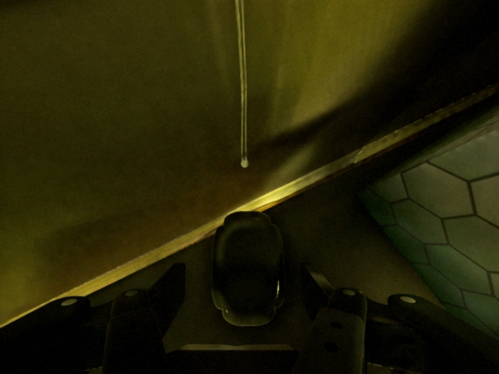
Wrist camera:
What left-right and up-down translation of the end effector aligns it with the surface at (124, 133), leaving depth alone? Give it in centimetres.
left 10.3 cm and up 10.2 cm
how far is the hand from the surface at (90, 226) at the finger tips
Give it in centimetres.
29.6 cm
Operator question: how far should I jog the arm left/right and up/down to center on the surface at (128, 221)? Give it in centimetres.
left 20.6 cm and up 0.0 cm
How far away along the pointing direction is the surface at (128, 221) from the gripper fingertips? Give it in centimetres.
23.5 cm
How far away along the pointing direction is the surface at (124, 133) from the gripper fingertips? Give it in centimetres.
4.7 cm
